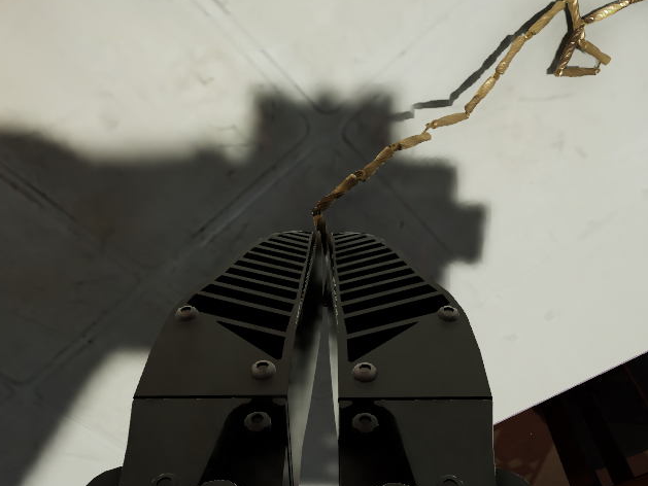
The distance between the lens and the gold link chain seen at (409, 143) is 12.9 centimetres.
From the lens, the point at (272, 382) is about 7.8 centimetres away.
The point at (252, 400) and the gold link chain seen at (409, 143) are 7.8 centimetres apart.
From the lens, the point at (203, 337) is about 8.8 centimetres away.
